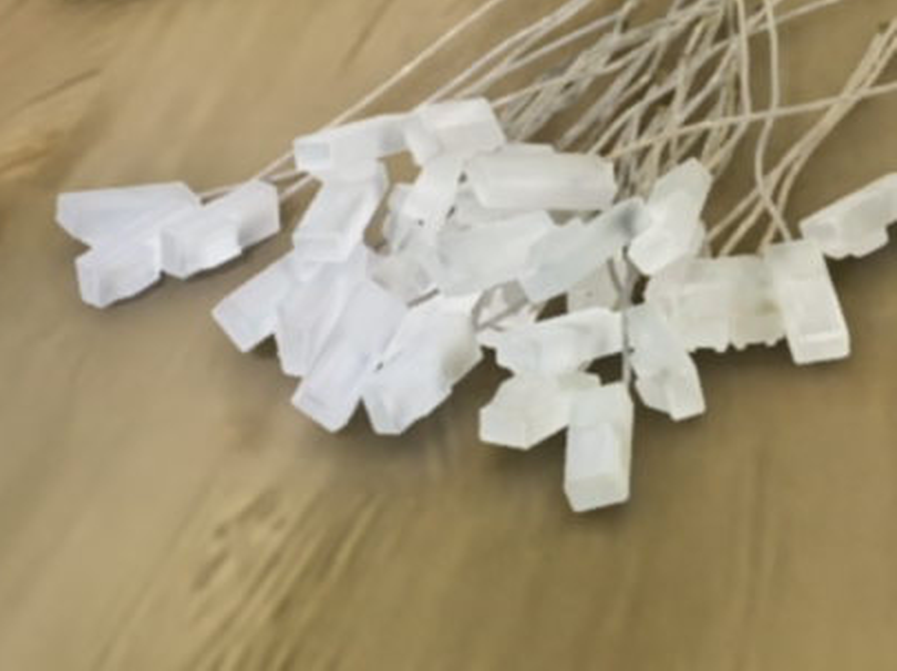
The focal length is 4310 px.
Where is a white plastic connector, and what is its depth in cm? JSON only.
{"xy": [339, 142], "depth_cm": 75.7}
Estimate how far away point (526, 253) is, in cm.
74.5
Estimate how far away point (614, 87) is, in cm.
83.4
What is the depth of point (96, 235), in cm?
80.6
